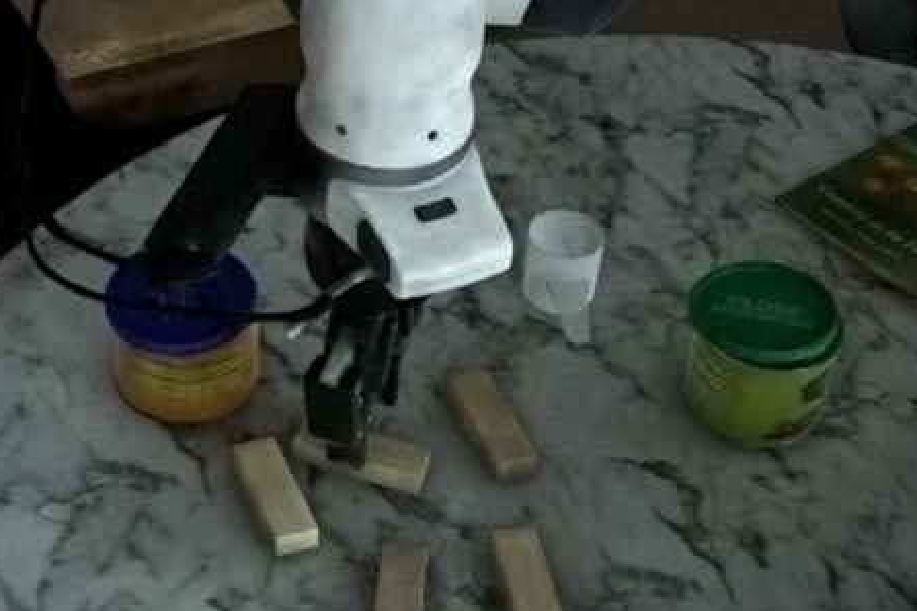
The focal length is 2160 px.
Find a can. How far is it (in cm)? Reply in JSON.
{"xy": [723, 398], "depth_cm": 125.5}
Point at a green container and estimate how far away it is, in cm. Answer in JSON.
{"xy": [747, 300], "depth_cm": 126.1}
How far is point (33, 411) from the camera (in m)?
1.251
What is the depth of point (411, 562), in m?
1.170
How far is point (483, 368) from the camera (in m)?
1.302
